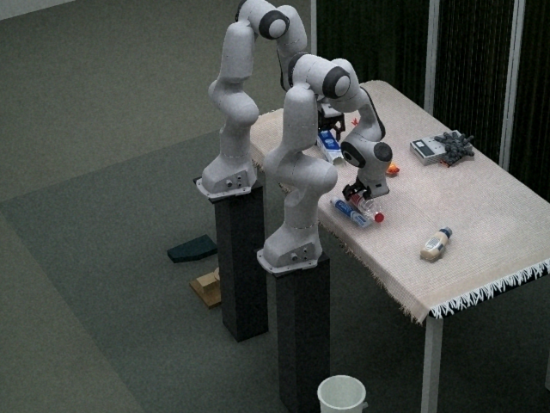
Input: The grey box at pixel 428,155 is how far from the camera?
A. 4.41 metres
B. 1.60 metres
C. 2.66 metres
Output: A
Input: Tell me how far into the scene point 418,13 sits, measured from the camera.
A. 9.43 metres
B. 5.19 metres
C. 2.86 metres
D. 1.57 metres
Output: B
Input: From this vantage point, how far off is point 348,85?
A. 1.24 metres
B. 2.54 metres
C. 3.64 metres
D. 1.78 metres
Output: C
